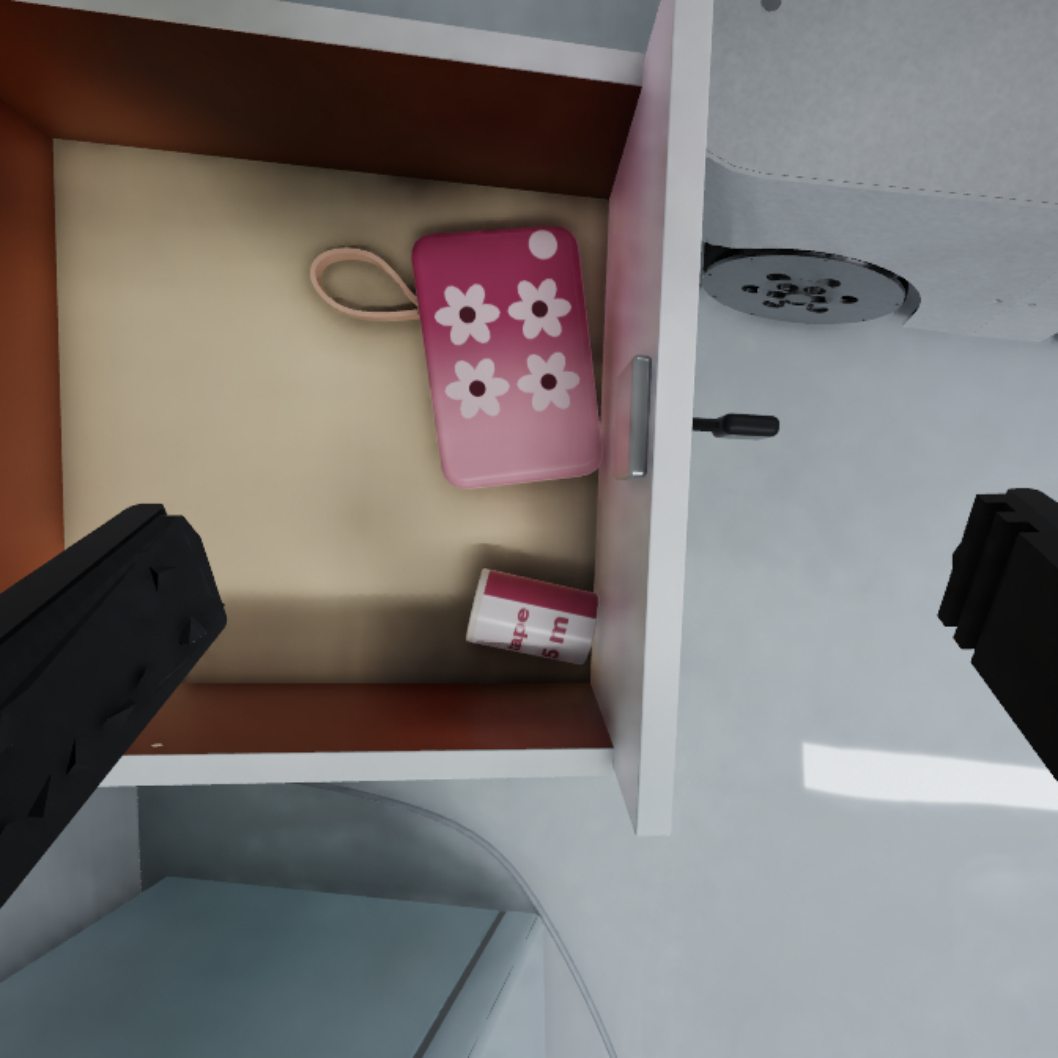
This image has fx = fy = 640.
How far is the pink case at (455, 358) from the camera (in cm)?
31.8
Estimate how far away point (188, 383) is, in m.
0.33
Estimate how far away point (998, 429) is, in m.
0.68
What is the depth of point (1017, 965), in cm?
71.3
